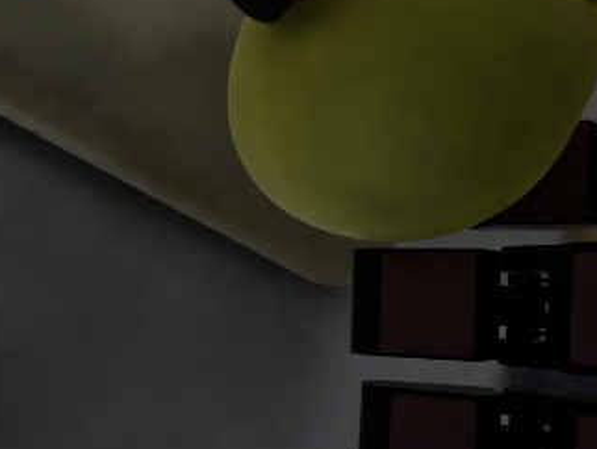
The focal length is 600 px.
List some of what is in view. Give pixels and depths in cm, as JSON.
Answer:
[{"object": "yellow-green fruit", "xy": [351, 84], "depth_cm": 11.3}]

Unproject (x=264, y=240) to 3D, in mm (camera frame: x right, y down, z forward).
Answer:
(-11, 5, 186)

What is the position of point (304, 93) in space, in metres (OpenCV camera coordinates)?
(0.001, -0.024, 0.118)

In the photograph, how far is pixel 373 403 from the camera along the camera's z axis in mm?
140

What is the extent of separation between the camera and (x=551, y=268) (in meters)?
0.143

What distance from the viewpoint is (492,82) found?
0.362ft

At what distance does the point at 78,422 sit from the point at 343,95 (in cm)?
11.5

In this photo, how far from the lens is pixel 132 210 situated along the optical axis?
0.171 m

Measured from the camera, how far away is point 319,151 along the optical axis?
0.398 ft

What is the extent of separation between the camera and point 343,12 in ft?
0.372

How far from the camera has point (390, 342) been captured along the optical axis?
0.142m

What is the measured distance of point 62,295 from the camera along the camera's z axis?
6.23 inches

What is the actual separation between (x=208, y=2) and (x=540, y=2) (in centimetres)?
10.3
